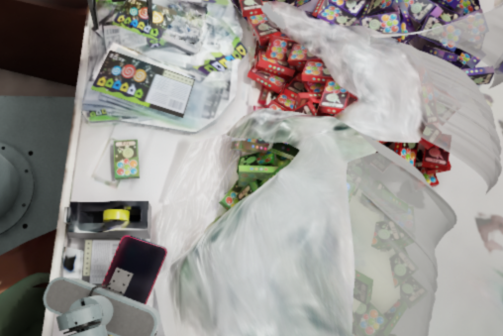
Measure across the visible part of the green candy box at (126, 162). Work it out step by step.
True size: about 8.0 cm
Edges: (125, 139), (127, 179)
Size in the image = sqrt((127 - 125)^2 + (179 - 139)^2) = 40 px
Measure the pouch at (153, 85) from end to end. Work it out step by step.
True size: about 18.8 cm
Edges: (100, 69), (188, 97)
Size in the image = sqrt((188 - 100)^2 + (97 - 69)^2) = 92 px
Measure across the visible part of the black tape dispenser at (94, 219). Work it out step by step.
True size: about 15.6 cm
Edges: (63, 219), (151, 219)
Size in the image = 151 - 63 = 88 px
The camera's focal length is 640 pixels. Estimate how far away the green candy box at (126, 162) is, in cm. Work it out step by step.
Depth = focal length * true size / size in the image = 640 * 8.0 / 40 = 128.0 cm
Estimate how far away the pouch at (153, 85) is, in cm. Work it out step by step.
Depth = focal length * true size / size in the image = 640 * 18.8 / 92 = 130.8 cm
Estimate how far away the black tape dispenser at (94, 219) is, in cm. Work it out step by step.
Depth = focal length * true size / size in the image = 640 * 15.6 / 88 = 113.5 cm
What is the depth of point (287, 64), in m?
1.319
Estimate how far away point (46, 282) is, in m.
1.253
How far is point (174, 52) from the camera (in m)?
1.304
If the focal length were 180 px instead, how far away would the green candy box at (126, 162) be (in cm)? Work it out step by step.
Depth = focal length * true size / size in the image = 180 * 8.0 / 40 = 36.0 cm
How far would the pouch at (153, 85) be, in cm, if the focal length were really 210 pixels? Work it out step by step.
Depth = focal length * true size / size in the image = 210 * 18.8 / 92 = 42.9 cm
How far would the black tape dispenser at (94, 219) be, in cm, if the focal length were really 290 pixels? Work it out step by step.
Depth = focal length * true size / size in the image = 290 * 15.6 / 88 = 51.4 cm
